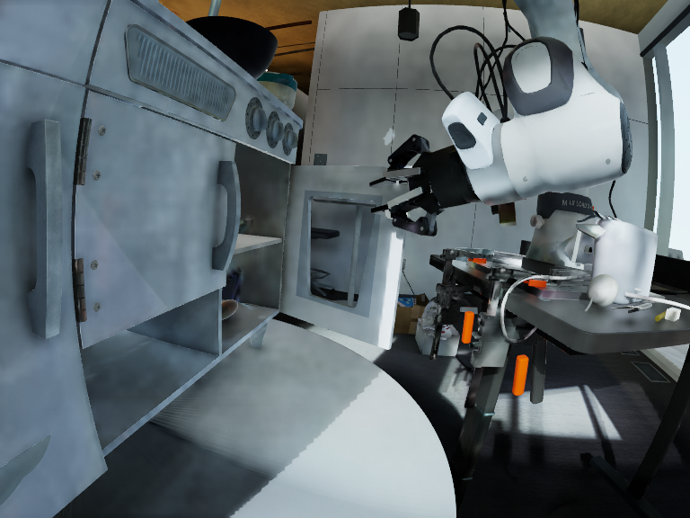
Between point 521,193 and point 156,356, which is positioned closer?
point 521,193

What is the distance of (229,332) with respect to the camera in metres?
0.536

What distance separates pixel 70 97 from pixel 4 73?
0.176ft

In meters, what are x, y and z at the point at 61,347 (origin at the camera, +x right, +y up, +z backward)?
(-0.190, -0.059, -0.176)

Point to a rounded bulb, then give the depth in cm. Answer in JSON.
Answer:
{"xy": [599, 290], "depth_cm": 40.1}

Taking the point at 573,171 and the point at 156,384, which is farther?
the point at 156,384

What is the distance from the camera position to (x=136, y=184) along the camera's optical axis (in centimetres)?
24.3

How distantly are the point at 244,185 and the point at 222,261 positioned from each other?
324mm

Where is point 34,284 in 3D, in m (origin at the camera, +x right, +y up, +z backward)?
(-0.188, -0.015, -0.153)

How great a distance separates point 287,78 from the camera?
0.591 meters

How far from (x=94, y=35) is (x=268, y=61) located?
34.9 cm

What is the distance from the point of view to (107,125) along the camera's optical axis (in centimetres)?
19.8

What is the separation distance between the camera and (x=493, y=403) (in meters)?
0.627

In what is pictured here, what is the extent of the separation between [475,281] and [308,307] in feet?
1.029

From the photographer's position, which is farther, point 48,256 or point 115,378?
point 115,378

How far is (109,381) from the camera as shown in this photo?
0.323 metres

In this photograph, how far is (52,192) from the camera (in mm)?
139

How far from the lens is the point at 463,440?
0.697 m
